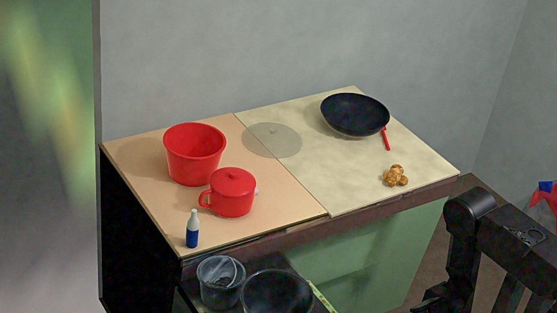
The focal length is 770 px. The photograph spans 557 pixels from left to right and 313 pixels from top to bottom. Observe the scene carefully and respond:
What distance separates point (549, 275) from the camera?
6.549ft

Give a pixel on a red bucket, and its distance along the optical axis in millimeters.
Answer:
(198,154), 2994 millimeters

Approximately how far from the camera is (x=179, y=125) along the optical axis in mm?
2912

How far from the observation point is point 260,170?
3002 millimetres

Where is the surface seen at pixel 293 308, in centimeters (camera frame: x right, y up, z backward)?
(4.8, -50.0, -252.0)

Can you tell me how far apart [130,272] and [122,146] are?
1.661 feet

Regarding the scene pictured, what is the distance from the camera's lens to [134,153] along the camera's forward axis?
2.992 m

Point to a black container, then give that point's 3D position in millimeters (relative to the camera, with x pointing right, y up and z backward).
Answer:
(265, 310), at (-42, -510, -2539)

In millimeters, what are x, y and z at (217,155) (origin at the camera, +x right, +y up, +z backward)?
(-224, 3, -2810)

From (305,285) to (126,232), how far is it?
34.21 inches

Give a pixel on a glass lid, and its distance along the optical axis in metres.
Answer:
(261,134), 3.143 metres

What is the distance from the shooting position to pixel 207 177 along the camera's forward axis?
2.862 metres

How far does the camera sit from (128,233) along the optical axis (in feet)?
9.718

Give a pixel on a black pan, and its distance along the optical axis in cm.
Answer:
(344, 116), 338.1 cm

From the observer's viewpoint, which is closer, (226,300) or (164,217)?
(226,300)

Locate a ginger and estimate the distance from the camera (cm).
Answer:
[395, 173], 299.8 cm

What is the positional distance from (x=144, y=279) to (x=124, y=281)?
26.2 centimetres

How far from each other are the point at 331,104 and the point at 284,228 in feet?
2.692

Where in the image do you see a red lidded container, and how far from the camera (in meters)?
(232, 187), 2.687 meters

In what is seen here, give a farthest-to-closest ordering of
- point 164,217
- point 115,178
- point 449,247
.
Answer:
point 115,178
point 164,217
point 449,247

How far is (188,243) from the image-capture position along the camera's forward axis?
2587 millimetres

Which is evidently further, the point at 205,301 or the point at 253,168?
the point at 253,168

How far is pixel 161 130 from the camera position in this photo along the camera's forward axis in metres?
3.143
